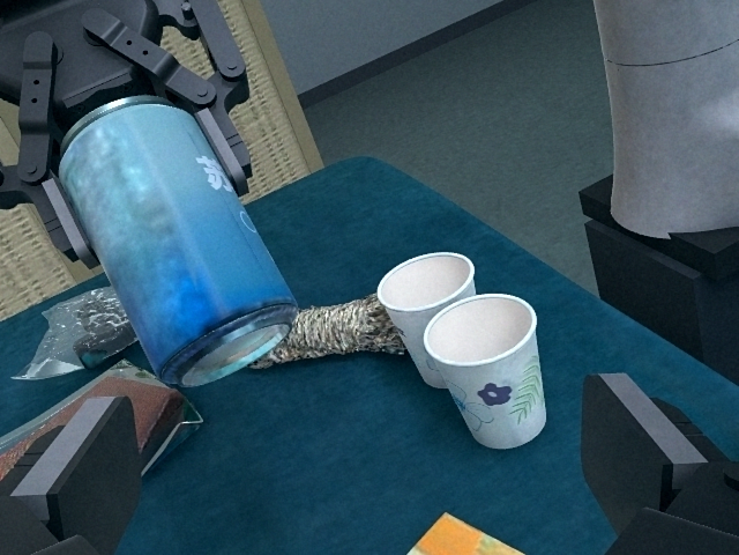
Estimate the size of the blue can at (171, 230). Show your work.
True size ≈ 12.6 cm
Edge pixels: (108, 103), (241, 368)
Apparent size = √((241 − 108)² + (368 − 103)²) = 297 px
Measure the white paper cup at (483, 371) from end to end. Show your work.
True size ≈ 10.1 cm
Edge pixels: (476, 296), (492, 448)
Apparent size = √((492 − 476)² + (448 − 296)²) = 153 px
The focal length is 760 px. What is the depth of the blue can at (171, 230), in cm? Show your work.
Depth = focal length × true size ÷ apparent size = 760 × 12.6 ÷ 297 = 32.2 cm
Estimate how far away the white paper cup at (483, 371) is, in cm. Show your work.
Depth = focal length × true size ÷ apparent size = 760 × 10.1 ÷ 153 = 50.2 cm
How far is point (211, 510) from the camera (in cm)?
54.6
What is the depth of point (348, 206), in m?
0.91
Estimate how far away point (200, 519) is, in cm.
54.2
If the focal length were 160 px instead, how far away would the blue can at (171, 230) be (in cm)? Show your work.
Depth = focal length × true size ÷ apparent size = 160 × 12.6 ÷ 297 = 6.8 cm
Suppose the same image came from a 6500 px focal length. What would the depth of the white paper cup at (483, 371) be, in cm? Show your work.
Depth = focal length × true size ÷ apparent size = 6500 × 10.1 ÷ 153 = 429.1 cm
